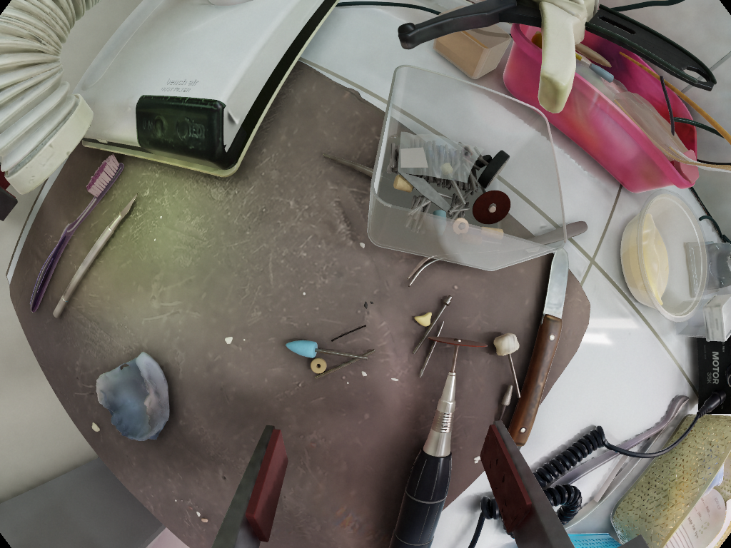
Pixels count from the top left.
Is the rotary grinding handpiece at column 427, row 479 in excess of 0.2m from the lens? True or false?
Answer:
false
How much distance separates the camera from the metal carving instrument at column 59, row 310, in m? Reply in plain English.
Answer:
Along the camera's viewing axis, the metal carving instrument at column 59, row 310 is 0.185m out.
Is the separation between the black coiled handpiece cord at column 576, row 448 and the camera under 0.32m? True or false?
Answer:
true
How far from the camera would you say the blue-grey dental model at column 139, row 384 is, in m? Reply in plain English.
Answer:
The range from the camera to the blue-grey dental model at column 139, row 384 is 0.175m.
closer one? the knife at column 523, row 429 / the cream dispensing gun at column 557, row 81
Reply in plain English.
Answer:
In the depth comparison of the knife at column 523, row 429 and the cream dispensing gun at column 557, row 81, the closer one is the cream dispensing gun.
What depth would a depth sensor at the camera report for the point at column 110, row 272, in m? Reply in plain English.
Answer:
The estimated depth of the point at column 110, row 272 from the camera is 0.195m.
